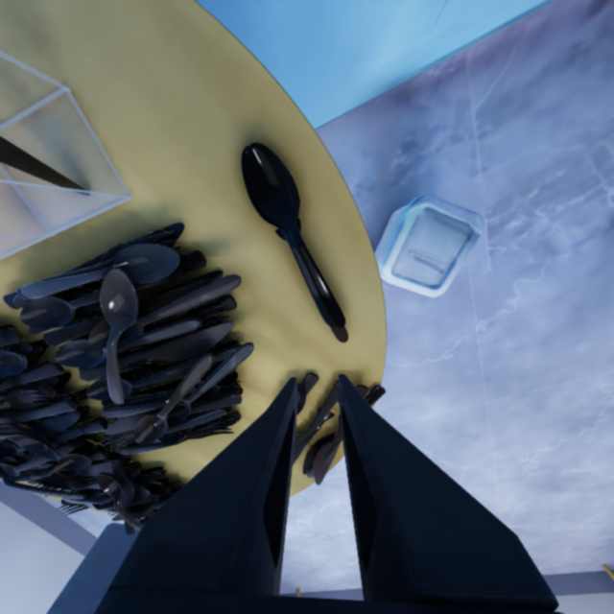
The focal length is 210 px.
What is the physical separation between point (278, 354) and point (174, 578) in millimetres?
164

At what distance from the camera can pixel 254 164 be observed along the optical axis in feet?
0.426

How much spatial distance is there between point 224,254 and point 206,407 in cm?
14.7

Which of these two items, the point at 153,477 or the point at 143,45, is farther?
the point at 153,477

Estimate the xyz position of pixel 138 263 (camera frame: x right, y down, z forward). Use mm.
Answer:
(-125, -32, 153)

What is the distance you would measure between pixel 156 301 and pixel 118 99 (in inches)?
5.06

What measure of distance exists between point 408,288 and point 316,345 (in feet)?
1.829

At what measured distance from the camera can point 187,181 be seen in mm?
144

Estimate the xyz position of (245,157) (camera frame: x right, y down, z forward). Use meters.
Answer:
(-0.039, -0.094, 0.130)

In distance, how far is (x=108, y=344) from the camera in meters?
0.158

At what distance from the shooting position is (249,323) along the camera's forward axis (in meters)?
0.185

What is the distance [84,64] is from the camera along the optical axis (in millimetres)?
122

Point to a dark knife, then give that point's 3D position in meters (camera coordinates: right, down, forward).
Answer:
(318, 466), at (0.013, 0.188, 0.243)

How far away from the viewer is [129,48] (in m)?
0.119

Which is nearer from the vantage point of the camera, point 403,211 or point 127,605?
point 127,605

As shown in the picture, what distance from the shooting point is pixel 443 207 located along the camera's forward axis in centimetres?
55.7

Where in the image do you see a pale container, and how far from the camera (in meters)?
(436, 237), 0.599 meters

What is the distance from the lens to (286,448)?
3.53 inches

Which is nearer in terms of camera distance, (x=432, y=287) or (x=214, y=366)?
(x=214, y=366)
